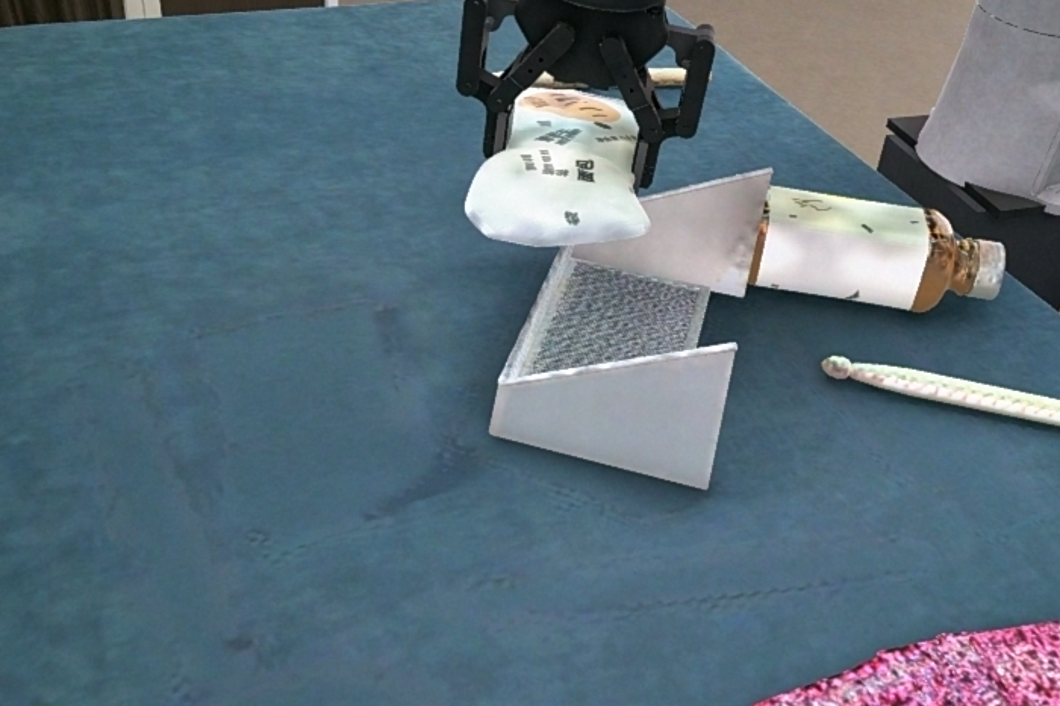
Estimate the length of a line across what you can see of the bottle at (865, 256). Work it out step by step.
Real size ≈ 7.2 cm
Opposite edges: (858, 301), (874, 201)
Size in pixels = sqrt((874 - 858)^2 + (301 - 201)^2) = 101 px
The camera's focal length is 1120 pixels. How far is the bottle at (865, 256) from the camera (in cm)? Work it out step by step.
Distance = focal length * real size / size in pixels = 1120 * 7.2 / 101 = 79.8 cm
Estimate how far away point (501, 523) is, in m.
0.583
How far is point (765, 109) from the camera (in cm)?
104.7
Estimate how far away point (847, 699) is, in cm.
51.4
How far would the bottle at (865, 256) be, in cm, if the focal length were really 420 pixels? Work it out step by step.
Distance = focal length * real size / size in pixels = 420 * 7.2 / 101 = 29.9 cm
